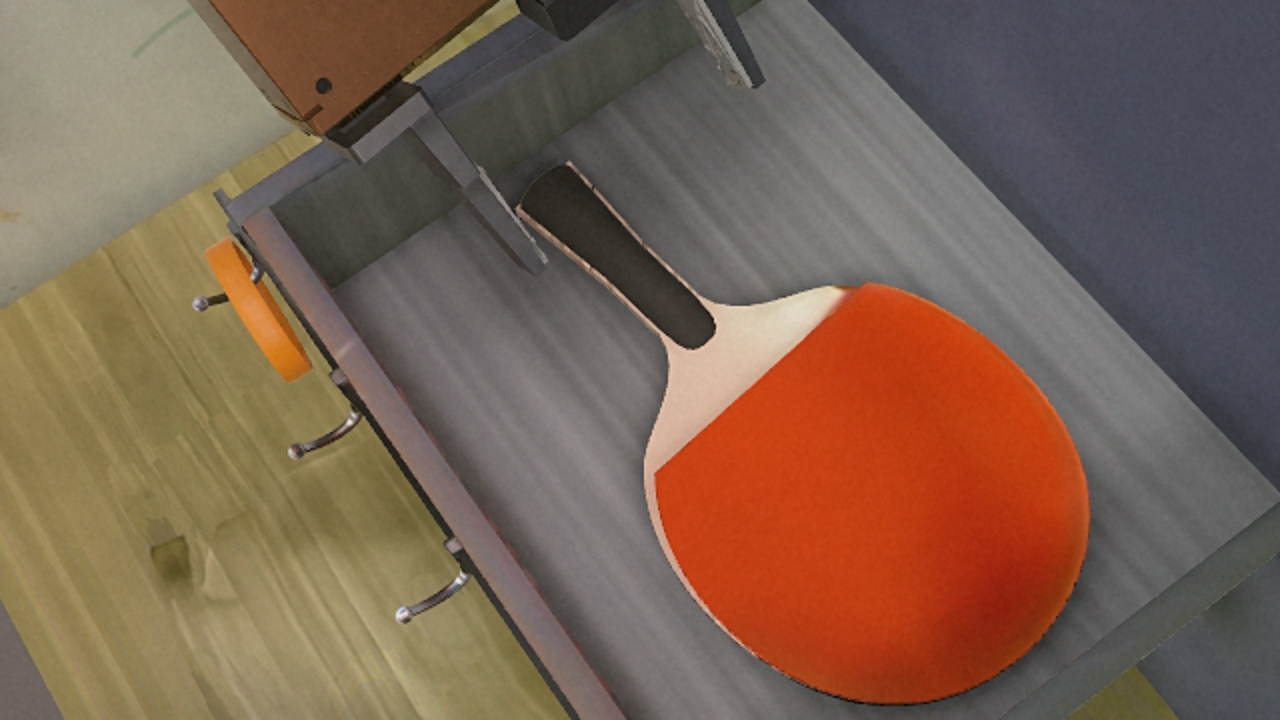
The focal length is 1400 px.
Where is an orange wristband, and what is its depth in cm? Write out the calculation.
Location: (267, 325)
Edge pixels: (217, 244), (299, 376)
Size in pixels = sqrt((299 - 217)^2 + (376 - 244)^2) = 155 px
True size ≈ 6.5 cm
Depth = focal length * true size / size in pixels = 1400 * 6.5 / 155 = 58.7 cm
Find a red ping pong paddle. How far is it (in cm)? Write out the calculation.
Location: (837, 499)
Edge pixels: (710, 619), (838, 286)
Size in pixels = sqrt((838 - 710)^2 + (619 - 286)^2) = 357 px
True size ≈ 14.2 cm
Depth = focal length * true size / size in pixels = 1400 * 14.2 / 357 = 55.7 cm
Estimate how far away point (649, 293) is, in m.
0.556
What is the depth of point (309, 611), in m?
0.880
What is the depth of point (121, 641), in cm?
88.5
